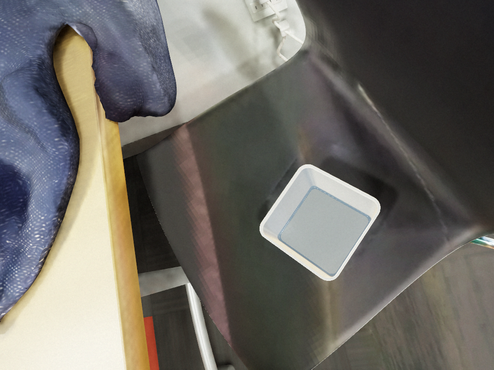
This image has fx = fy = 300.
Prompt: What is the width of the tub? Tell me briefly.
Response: Something like 13.3cm.

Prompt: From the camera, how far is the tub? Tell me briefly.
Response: Roughly 50.0cm.

